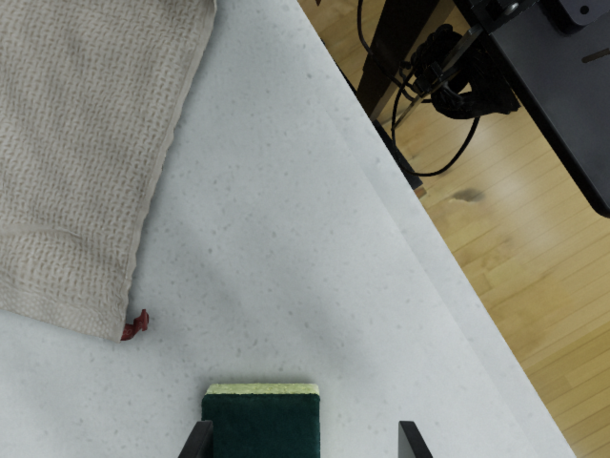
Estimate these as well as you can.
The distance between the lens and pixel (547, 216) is 100.8 centimeters.
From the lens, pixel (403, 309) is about 18.7 centimeters away.
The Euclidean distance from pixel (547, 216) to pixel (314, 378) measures 115.9 centimeters.
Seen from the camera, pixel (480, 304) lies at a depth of 18.6 centimeters.
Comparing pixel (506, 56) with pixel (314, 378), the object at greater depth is pixel (506, 56).
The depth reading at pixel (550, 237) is 101.1 centimeters.
